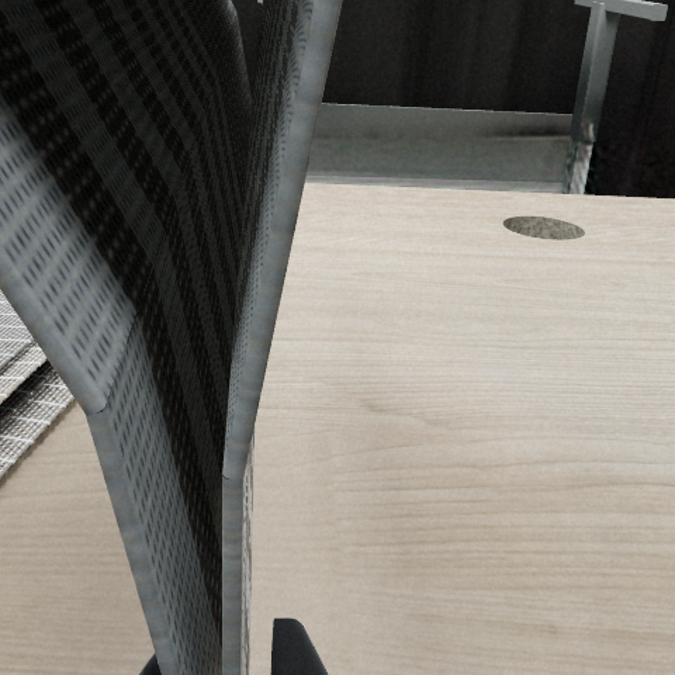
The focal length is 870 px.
Question: Find which of the point at (x=130, y=671) and the point at (x=556, y=578) is closer to the robot's fingertips.
Answer: Nearer: the point at (x=130, y=671)

Question: After a 60 millimetres push forward along its pointing axis, is the end effector still shy of the point at (x=6, y=491)? (Y/N)
Answer: Y

Question: By how much, and which way, is the point at (x=6, y=491) off to the side of the gripper? I need it in millimeters.
Answer: From here, 79 millimetres left.

